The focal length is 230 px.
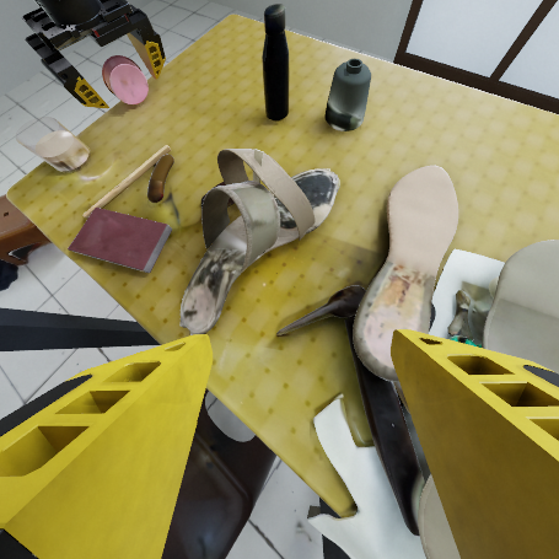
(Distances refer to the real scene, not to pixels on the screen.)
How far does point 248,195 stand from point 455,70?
181.8 centimetres

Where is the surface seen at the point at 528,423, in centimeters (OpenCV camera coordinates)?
(4.6, 2.4, 4.5)

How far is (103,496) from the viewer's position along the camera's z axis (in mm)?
54

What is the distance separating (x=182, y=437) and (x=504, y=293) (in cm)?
23.5

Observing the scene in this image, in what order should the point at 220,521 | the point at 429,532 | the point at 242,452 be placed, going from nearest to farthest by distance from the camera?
1. the point at 429,532
2. the point at 220,521
3. the point at 242,452

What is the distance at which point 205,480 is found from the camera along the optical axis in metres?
0.496

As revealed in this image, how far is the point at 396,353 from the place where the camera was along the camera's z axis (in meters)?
0.091

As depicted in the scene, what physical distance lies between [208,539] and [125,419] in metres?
0.576

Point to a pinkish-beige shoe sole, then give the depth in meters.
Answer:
(390, 299), 0.186 meters

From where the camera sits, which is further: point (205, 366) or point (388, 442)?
point (388, 442)

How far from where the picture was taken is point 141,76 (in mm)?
302

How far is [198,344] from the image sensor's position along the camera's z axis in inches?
3.51

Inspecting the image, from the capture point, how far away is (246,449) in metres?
0.574

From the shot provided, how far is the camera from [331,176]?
0.841 feet

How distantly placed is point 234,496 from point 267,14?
0.694 metres

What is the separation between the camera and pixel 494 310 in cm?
17.7

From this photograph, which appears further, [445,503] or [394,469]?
[394,469]

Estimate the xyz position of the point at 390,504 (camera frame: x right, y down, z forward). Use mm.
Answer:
(83, 154, 196)
